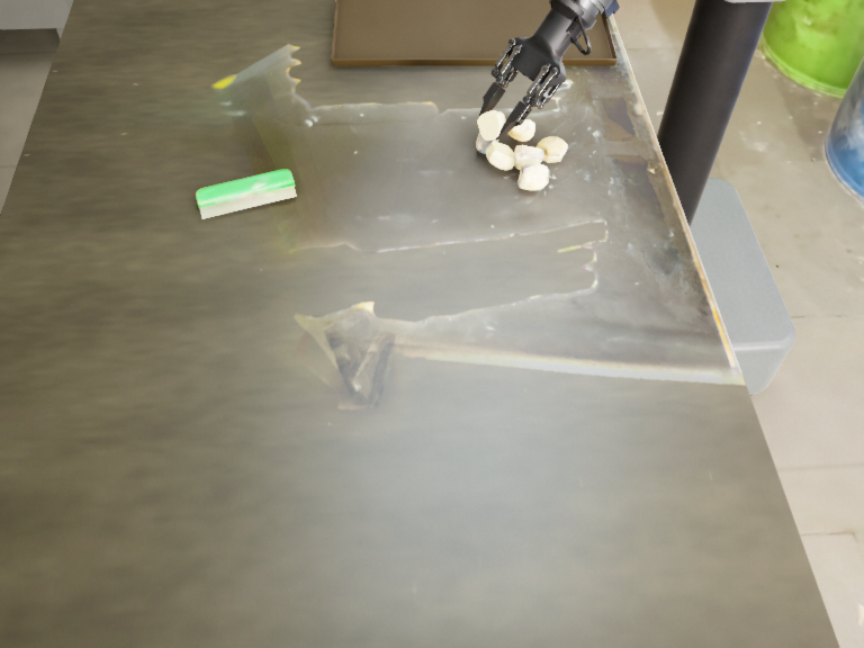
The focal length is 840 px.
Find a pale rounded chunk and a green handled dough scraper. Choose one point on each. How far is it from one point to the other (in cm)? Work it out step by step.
Pale rounded chunk: pixel (551, 147), depth ≈ 119.0 cm
Green handled dough scraper: pixel (242, 190), depth ≈ 114.1 cm
Gap across the image ≈ 43.2 cm
Depth gap = 119.0 − 114.1 = 4.9 cm
Distance = √(gap across the image² + depth gap²) = √(43.2² + 4.9²) = 43.5 cm
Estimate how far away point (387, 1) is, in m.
1.45
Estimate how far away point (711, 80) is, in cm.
156.8
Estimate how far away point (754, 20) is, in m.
1.47
